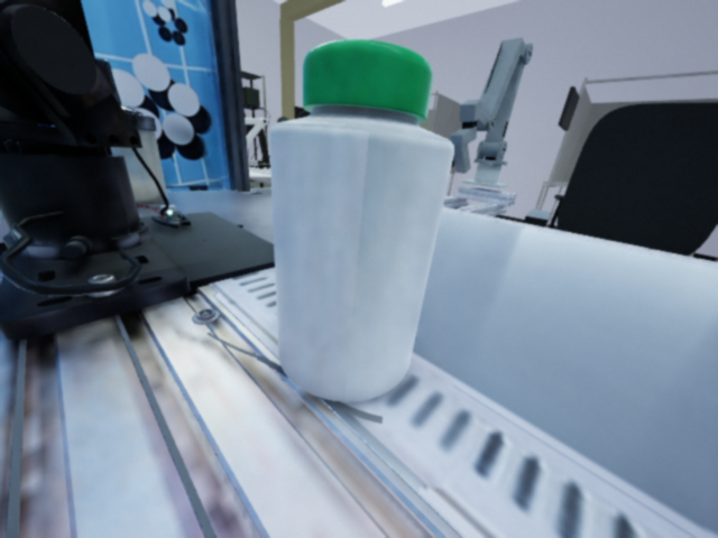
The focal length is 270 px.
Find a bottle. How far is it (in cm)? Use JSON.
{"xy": [379, 172], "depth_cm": 6.5}
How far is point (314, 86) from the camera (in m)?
0.072
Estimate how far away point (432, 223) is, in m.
0.081
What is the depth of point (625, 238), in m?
1.069
